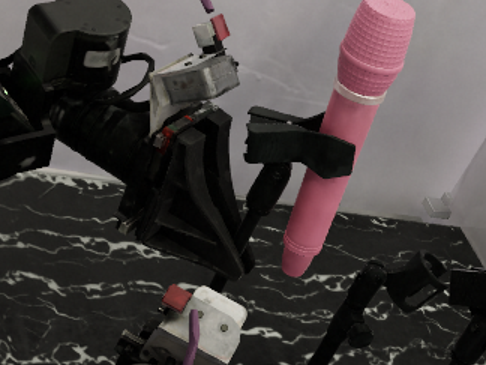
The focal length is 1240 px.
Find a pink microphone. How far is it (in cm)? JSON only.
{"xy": [384, 39], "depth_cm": 83.0}
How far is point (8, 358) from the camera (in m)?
1.054
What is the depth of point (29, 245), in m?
1.176
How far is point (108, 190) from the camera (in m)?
1.298
